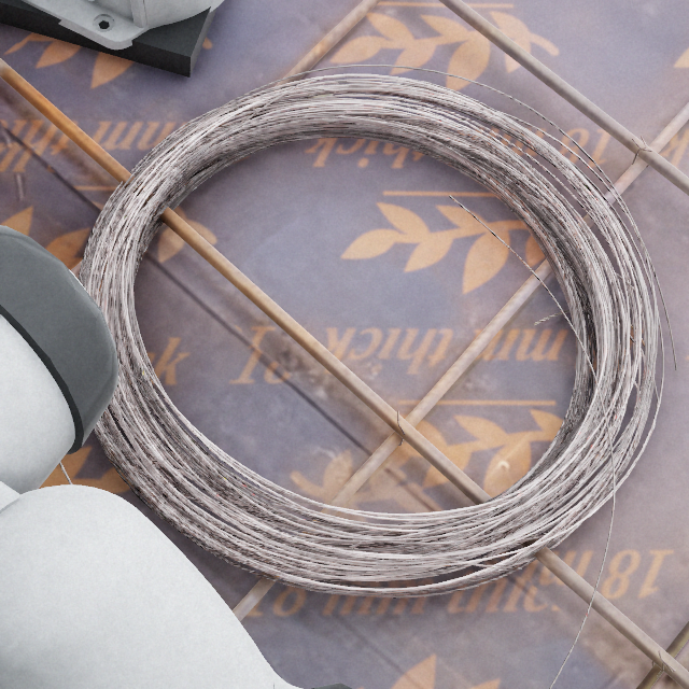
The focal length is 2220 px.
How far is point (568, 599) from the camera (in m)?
1.555
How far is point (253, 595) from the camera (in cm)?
151.7
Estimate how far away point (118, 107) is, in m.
1.712
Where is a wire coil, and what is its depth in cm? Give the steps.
Location: (409, 551)
Edges: (94, 223), (650, 438)
Apparent size = √((650 - 94)² + (438 - 223)²) = 596 px
Real size ≈ 43.1 cm
Distance from the camera = focal length × real size / apparent size = 2220 × 43.1 / 596 = 160.5 cm
